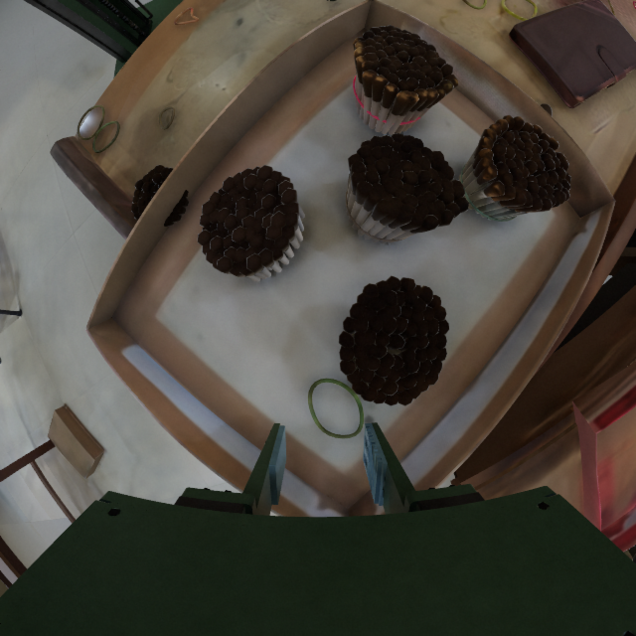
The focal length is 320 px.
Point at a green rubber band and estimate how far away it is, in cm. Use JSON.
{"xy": [362, 417], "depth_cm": 21.4}
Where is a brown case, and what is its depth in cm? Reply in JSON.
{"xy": [573, 75], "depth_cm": 16.0}
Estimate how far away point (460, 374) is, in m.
0.213
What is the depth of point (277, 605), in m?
0.050
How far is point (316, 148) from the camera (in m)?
0.204
